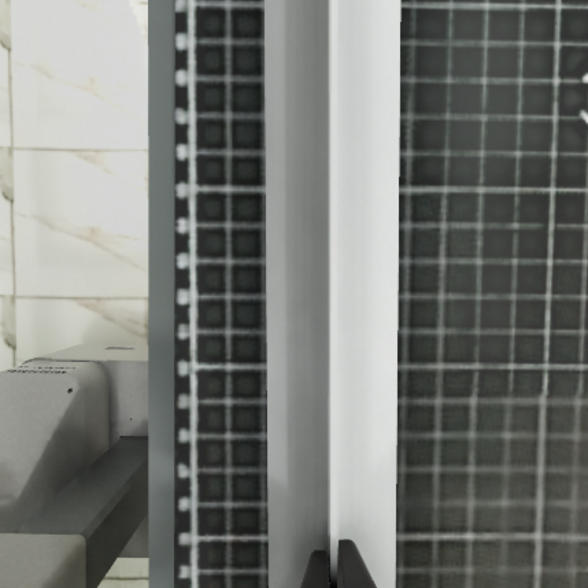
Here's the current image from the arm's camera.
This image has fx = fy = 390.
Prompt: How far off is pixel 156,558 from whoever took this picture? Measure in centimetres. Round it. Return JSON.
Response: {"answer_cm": 12}

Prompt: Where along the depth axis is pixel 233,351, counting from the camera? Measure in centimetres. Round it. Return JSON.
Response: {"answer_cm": 11}

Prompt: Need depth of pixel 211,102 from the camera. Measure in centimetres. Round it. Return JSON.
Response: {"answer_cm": 11}

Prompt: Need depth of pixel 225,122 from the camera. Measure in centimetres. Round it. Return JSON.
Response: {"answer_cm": 11}

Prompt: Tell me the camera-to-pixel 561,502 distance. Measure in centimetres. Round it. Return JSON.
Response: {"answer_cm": 11}

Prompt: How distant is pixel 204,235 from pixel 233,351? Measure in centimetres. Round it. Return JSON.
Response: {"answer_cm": 3}

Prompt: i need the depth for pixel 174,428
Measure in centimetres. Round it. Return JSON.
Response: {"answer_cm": 11}

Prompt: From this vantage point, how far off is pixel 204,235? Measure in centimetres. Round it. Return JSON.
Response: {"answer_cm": 11}

